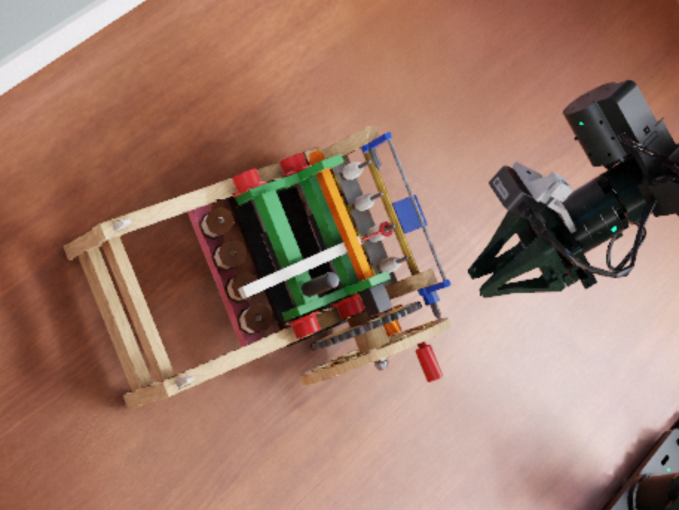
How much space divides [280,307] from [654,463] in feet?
1.625

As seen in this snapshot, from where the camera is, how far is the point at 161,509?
1.444m

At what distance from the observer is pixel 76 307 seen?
1.444m

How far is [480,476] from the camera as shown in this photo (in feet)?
5.450

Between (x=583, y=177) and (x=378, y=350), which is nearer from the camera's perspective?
(x=378, y=350)

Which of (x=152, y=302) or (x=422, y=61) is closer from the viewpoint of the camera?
(x=152, y=302)

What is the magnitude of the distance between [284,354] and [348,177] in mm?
190

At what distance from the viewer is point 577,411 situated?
1.759 m

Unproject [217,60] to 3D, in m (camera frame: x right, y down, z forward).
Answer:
(-0.123, -0.196, 1.596)

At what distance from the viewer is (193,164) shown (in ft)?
5.088

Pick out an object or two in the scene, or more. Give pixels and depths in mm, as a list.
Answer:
- rail (168,207): 1405 mm
- blue bracket (410,208): 1531 mm

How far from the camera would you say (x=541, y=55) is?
185.8 centimetres

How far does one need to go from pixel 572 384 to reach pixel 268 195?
511 millimetres

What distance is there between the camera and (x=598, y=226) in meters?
1.476

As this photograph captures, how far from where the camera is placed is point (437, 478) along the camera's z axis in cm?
162.9

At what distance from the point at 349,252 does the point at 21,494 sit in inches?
14.22

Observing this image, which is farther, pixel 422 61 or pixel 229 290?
pixel 422 61

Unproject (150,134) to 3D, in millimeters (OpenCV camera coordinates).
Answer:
(-182, -116, 1531)
